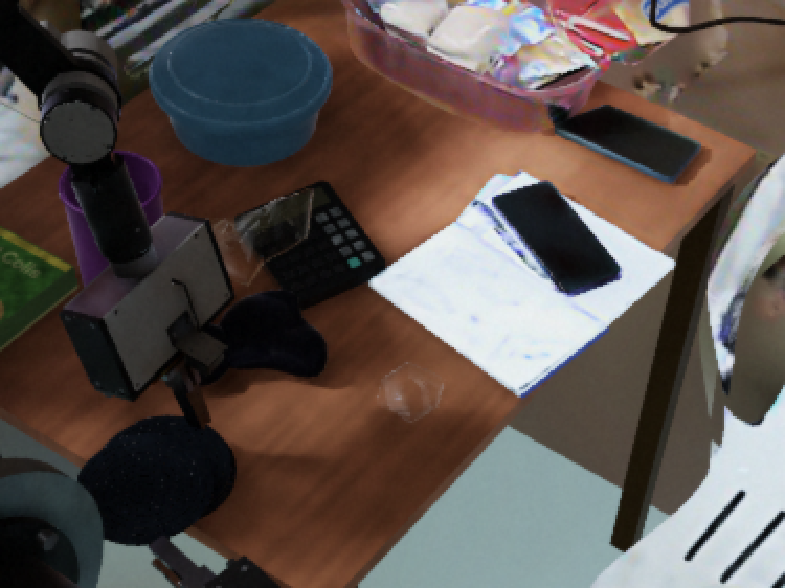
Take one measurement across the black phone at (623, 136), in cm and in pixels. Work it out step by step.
Actual span ~ 14.3 cm
Endpoints: (575, 116), (688, 164)
Apparent span = sqrt((688 - 575)**2 + (164 - 116)**2) = 123 px
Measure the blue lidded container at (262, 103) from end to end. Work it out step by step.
Actual span ~ 18.6 cm
Endpoints: (152, 93), (330, 93)
Apparent span = 330 - 152 = 178 px
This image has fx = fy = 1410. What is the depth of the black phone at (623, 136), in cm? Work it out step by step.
Distance = focal length * actual span / apparent span = 1410 * 14.3 / 123 = 163.9 cm
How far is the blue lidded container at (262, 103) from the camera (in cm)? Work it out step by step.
Distance = focal length * actual span / apparent span = 1410 * 18.6 / 178 = 147.3 cm
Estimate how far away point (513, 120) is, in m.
1.576
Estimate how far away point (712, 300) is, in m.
1.591
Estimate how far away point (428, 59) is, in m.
1.570
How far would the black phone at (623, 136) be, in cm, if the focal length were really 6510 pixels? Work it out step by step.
Distance = focal length * actual span / apparent span = 6510 * 14.3 / 123 = 756.9 cm
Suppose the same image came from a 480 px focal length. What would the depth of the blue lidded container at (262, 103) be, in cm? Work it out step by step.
Distance = focal length * actual span / apparent span = 480 * 18.6 / 178 = 50.2 cm
